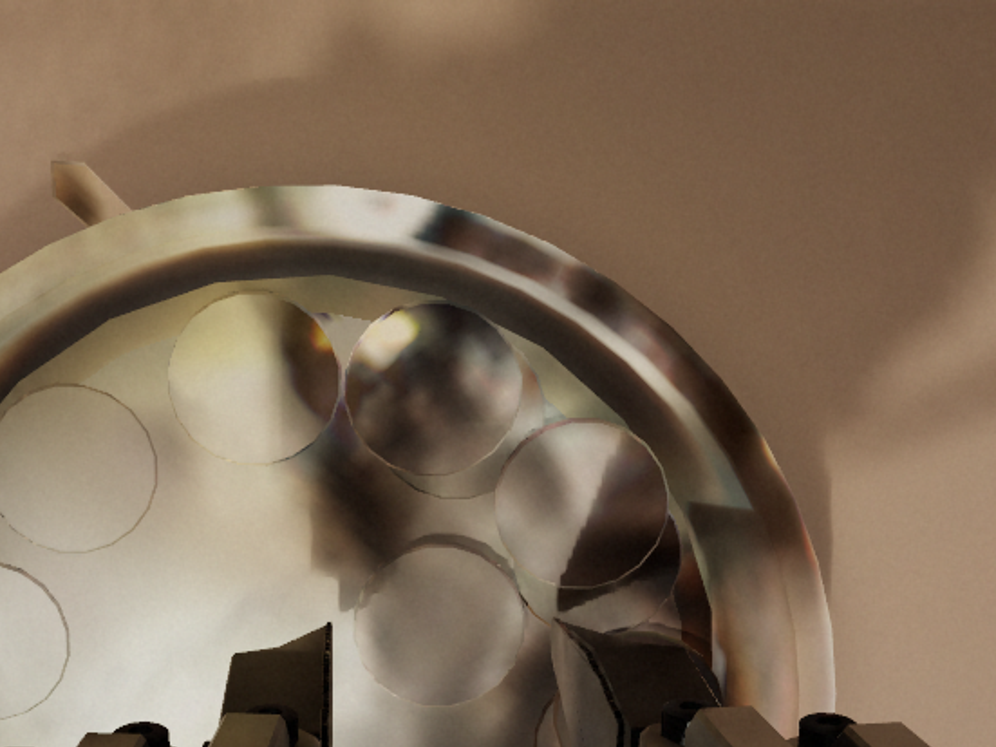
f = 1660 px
Question: Please report the distance between the lens and the point at column 192, row 686. I need it in inches. No need to be exact.
Answer: Around 10 inches

Question: to point at the point at column 590, row 467 how must the gripper move in left right and up down
I need it in inches. No need to be exact.
Answer: Right by 1 inch, then up by 1 inch

Question: Is the point at column 422, row 746 within a radius of 2 inches around the gripper fingertips? Return a boolean.
Answer: True

